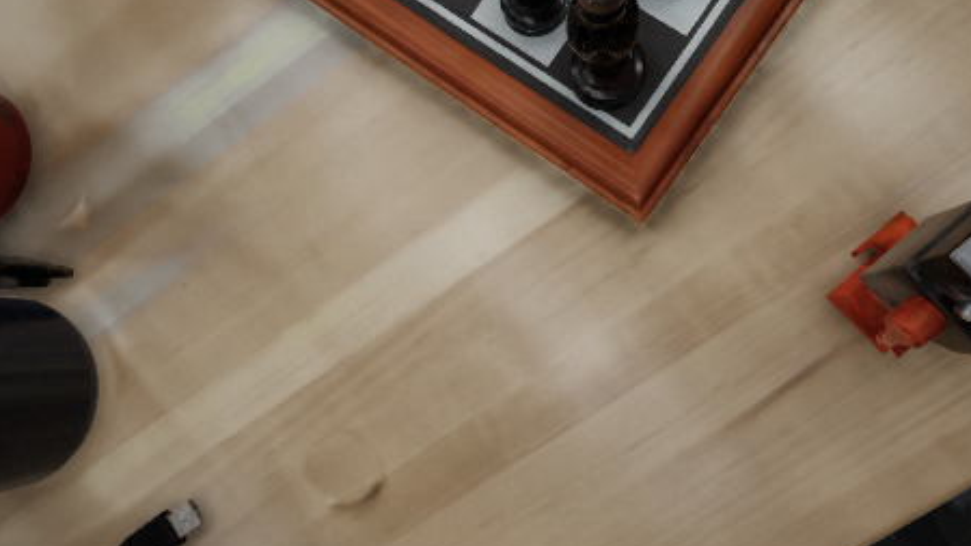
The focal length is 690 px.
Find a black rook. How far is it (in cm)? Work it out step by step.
Position in the image: (609, 29)
Opposite edges: (567, 34), (638, 28)
Apparent span = sqrt((638 - 567)^2 + (34 - 28)^2) = 71 px
True span ≈ 2.3 cm
Distance from the camera = focal length * true span / apparent span = 690 * 2.3 / 71 = 22.4 cm
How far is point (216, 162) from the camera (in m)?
0.326
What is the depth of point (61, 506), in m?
0.328
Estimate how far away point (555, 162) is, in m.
0.283
